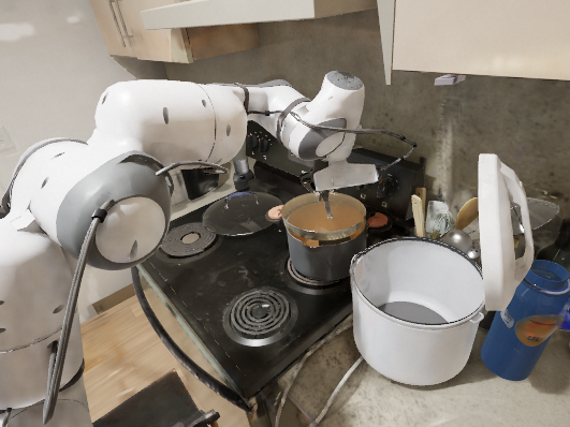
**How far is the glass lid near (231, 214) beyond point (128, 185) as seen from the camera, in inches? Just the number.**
36.1

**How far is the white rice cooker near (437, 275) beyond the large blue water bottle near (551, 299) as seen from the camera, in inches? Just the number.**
10.3

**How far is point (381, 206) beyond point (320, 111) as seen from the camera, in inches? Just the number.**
13.9

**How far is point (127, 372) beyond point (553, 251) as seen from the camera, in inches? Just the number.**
45.5

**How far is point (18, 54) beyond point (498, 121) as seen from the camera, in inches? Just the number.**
32.8

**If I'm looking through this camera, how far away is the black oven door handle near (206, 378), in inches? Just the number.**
31.7

